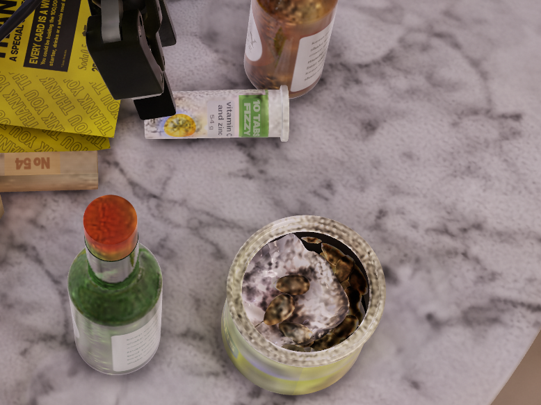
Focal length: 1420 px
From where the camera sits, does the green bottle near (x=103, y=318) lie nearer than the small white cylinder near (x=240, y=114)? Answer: Yes.
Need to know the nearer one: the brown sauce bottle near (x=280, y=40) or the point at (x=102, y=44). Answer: The point at (x=102, y=44).
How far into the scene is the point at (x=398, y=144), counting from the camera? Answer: 87.6 cm.
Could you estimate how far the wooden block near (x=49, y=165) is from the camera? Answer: 82.2 cm.
